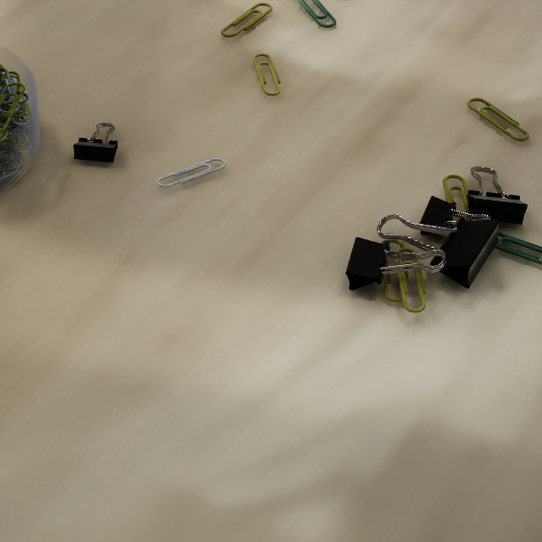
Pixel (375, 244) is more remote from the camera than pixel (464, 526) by 8.6 centimetres.
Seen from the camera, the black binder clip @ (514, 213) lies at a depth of 51.7 centimetres.
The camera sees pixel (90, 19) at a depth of 63.1 centimetres.
